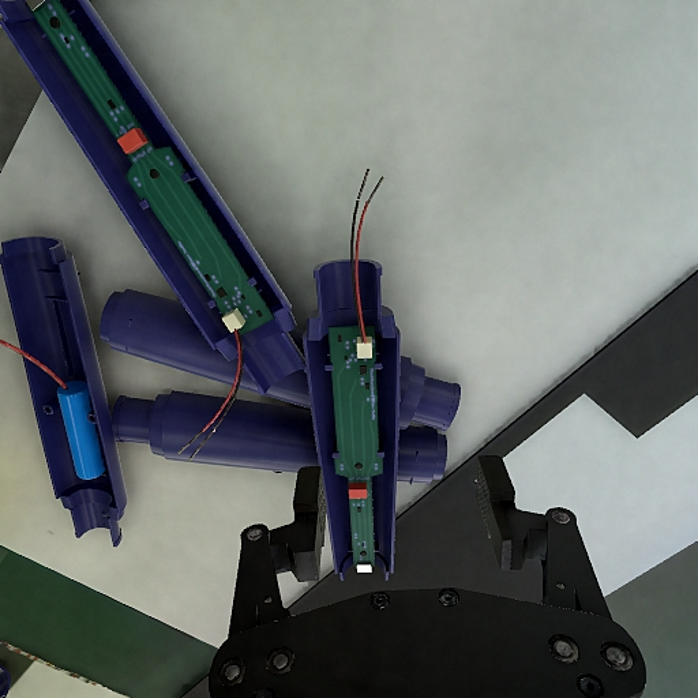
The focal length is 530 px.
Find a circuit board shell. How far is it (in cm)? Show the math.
Location: (360, 442)
Edge pixels: (307, 378), (399, 378)
Apparent size = 399 - 307 = 92 px
Physical size ≈ 3.8 cm
Depth = focal length · physical size / apparent size = 530 · 3.8 / 92 = 21.9 cm
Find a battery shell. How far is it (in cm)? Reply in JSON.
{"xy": [77, 428], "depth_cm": 25.6}
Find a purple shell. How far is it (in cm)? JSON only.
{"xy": [181, 201], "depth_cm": 20.4}
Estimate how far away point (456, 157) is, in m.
0.211
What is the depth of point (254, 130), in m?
0.209
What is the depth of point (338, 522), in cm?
26.7
